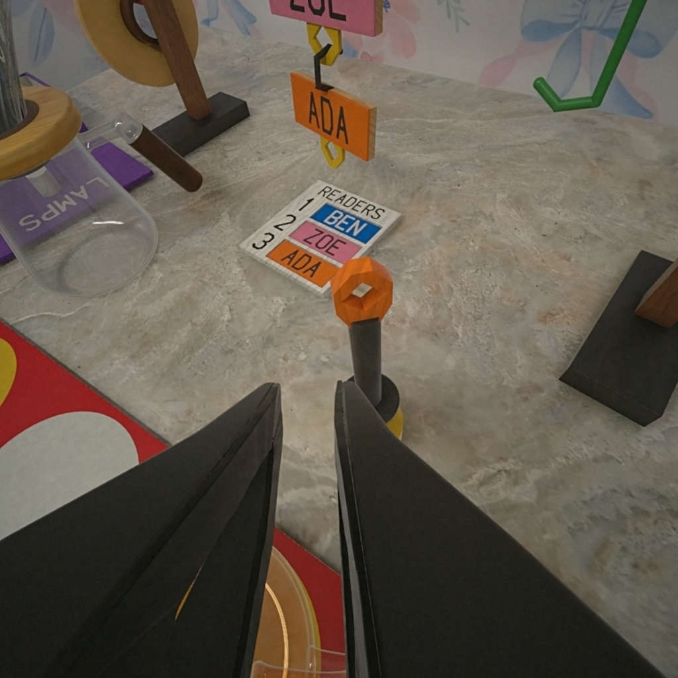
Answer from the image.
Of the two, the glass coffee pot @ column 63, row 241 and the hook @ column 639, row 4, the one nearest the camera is the hook.
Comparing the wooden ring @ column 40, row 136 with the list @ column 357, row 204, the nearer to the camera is the wooden ring.
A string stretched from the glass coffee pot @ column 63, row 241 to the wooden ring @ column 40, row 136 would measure 7.1 cm.
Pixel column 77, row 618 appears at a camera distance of 2.6 cm.
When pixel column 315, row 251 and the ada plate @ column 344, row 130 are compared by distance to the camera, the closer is the ada plate @ column 344, row 130.
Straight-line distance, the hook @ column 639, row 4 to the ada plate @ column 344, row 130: 16.7 cm.
